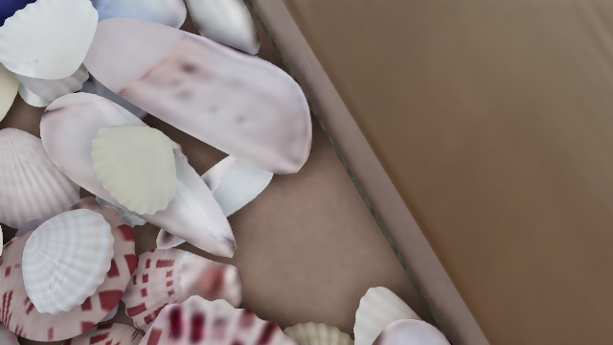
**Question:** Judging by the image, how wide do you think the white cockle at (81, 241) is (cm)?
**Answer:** 2.2 cm

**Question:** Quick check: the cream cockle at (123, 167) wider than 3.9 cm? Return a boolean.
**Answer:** False

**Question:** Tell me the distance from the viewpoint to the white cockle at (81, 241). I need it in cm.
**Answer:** 46.4 cm

